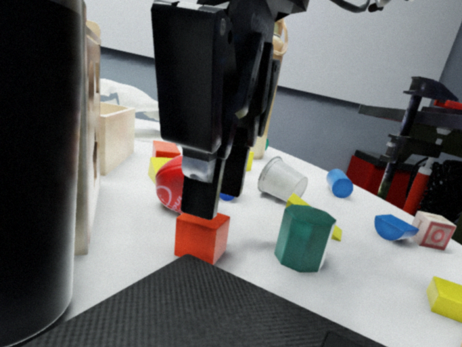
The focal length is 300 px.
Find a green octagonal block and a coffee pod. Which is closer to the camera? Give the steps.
Green octagonal block: at (301, 245), depth ≈ 21.8 cm
Coffee pod: at (279, 177), depth ≈ 35.3 cm
Depths: 21.8 < 35.3
Closer: green octagonal block
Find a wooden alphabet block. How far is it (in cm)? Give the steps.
Location: (434, 227)
Edges: (429, 247), (436, 214)
Span in pixels = √((436 - 429)² + (247 - 214)²) = 34 px
Actual span ≈ 3.8 cm
Distance = focal length · actual span / span in pixels = 300 · 3.8 / 34 = 33.5 cm
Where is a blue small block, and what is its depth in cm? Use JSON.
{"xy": [382, 226], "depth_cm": 32.3}
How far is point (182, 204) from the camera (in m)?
0.183
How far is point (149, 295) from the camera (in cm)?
14.8
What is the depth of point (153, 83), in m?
1.570
